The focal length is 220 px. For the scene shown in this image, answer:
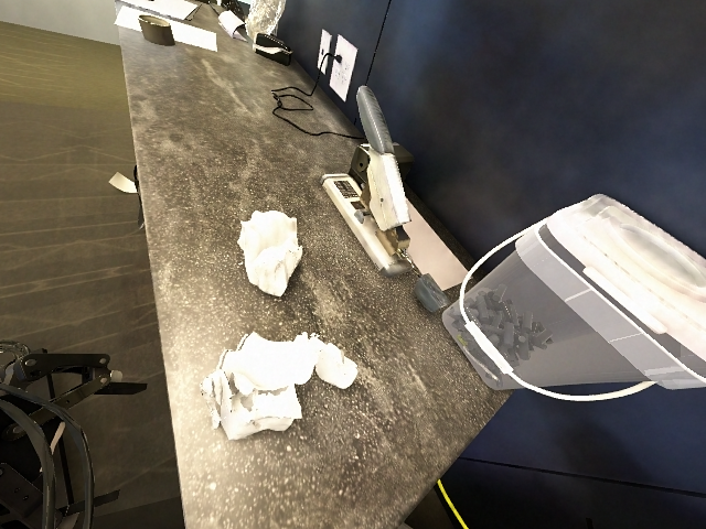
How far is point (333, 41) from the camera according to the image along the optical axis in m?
0.806

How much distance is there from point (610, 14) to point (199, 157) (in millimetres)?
728

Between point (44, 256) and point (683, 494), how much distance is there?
2122mm

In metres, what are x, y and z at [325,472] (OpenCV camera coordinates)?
(-0.030, 0.233, 0.247)

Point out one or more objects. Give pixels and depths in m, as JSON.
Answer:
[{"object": "tape roll", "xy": [156, 31], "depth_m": 0.697}, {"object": "heavy duty stapler", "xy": [375, 216], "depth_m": 0.446}, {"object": "clear plastic bucket", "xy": [526, 335], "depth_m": 0.285}, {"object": "white crumpled paper", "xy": [261, 369], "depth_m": 0.241}, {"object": "white paper sheet", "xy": [185, 35], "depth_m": 0.828}]

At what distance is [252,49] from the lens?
96.9cm

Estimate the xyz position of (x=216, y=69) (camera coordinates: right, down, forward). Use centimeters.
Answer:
(-46.2, -66.0, 74.6)

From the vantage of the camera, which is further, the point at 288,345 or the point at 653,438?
the point at 653,438

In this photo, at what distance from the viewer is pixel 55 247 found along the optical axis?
1053mm

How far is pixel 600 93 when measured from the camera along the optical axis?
335 mm

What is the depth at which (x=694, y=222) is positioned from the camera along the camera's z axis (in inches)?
11.69

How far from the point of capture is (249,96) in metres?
0.708

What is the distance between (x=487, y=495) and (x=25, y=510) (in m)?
1.054

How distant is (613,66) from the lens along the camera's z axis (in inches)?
12.59

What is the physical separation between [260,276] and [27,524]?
0.844ft

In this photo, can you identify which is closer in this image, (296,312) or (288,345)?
(288,345)

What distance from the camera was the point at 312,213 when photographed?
1.584 ft

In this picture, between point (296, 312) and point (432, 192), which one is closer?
point (296, 312)
